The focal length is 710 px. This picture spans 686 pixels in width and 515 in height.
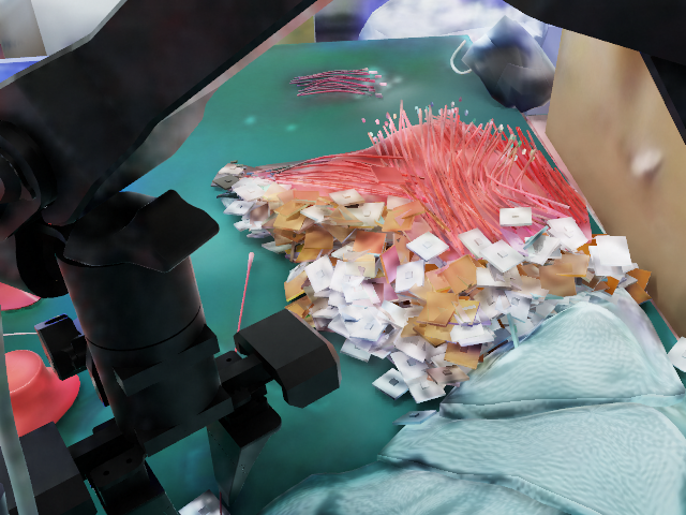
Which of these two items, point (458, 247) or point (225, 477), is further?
point (458, 247)

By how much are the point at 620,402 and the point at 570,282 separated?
3.25 inches

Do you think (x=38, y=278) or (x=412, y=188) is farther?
(x=412, y=188)

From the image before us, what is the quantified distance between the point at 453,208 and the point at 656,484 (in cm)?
25.2

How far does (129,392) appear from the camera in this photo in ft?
1.067

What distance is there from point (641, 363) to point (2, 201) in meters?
0.389

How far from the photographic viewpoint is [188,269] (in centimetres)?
32.8

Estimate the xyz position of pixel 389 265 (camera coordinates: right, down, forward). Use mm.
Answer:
(34, 6, 514)

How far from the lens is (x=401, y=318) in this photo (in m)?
0.505

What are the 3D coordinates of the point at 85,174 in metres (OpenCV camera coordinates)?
(-0.092, -0.030, 0.252)

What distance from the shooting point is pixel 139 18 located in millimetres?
212

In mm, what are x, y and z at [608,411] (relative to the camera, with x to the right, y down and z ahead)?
(163, 95, 436)

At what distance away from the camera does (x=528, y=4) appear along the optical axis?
5.13 inches

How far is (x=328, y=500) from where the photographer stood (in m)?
0.412

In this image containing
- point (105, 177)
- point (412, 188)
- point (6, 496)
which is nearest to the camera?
point (105, 177)

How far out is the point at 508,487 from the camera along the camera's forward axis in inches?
16.58

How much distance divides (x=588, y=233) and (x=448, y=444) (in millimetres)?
258

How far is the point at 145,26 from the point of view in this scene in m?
0.213

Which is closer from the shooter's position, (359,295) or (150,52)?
(150,52)

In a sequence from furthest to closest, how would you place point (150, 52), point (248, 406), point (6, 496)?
point (248, 406) → point (6, 496) → point (150, 52)

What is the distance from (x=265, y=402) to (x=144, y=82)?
0.223 metres

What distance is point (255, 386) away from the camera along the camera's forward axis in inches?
15.84

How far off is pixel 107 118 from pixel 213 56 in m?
0.059
